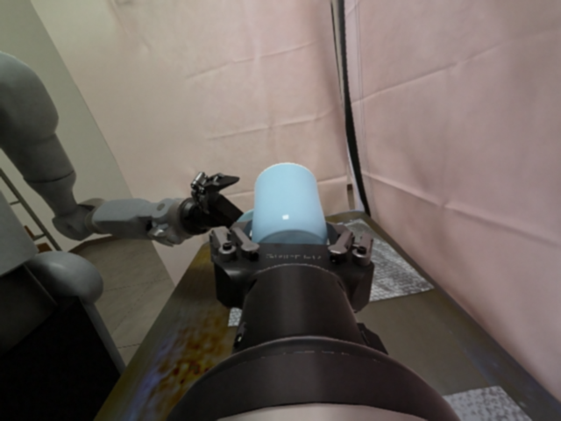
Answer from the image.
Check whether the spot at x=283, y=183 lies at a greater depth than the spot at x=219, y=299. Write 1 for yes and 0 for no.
1
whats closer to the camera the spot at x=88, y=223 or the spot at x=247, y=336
The spot at x=247, y=336
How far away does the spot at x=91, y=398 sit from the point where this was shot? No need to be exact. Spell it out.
Thirty-nine centimetres
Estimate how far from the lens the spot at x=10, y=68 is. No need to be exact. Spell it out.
Thirty-five centimetres
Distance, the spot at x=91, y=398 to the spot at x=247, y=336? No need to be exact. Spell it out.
Fifty-eight centimetres
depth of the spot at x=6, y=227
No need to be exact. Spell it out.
Twenty-nine centimetres
